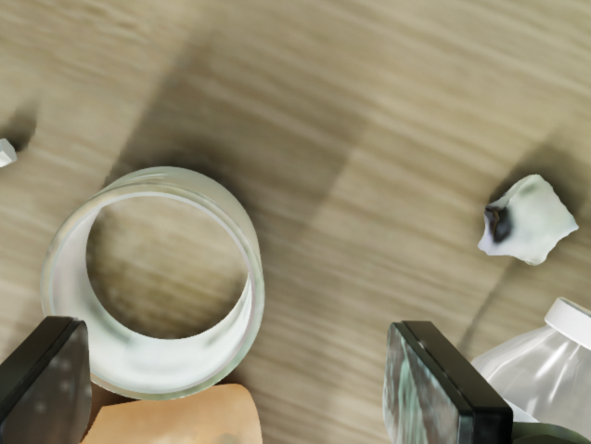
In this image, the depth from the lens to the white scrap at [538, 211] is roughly 23 cm.
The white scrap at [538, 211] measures 4 cm across.
